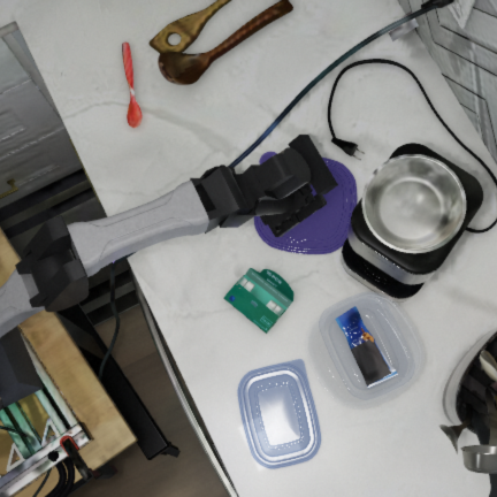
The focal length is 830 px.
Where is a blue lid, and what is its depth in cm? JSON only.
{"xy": [280, 422], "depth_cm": 134.0}
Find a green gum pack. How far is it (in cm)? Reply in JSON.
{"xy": [253, 298], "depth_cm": 137.6}
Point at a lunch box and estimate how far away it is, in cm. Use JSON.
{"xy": [372, 306], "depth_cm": 134.4}
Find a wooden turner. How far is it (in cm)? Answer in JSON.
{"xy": [199, 20], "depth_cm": 150.2}
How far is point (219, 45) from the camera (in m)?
1.49
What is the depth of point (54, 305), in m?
1.13
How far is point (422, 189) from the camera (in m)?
1.16
